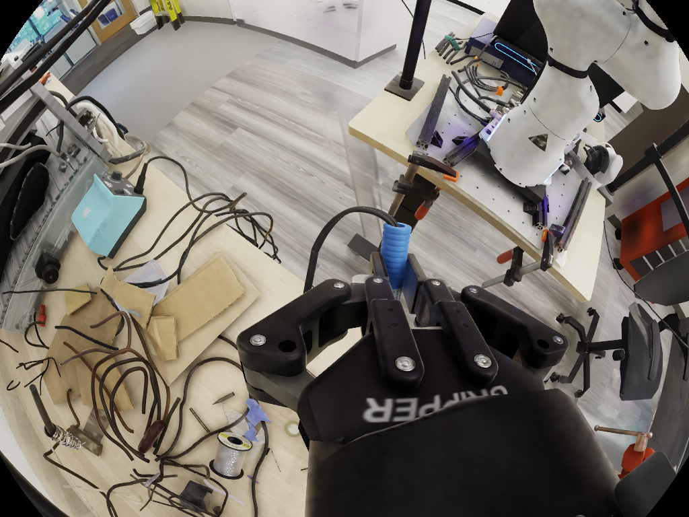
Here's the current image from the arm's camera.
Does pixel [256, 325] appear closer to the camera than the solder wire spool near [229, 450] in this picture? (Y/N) Y
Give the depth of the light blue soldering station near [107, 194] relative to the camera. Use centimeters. 34.7 centimeters
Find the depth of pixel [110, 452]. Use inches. 11.3 inches
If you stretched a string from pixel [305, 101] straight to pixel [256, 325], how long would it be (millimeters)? 2030 millimeters
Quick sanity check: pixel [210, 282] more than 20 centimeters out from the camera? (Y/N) Y
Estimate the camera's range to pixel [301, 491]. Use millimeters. 305 millimeters
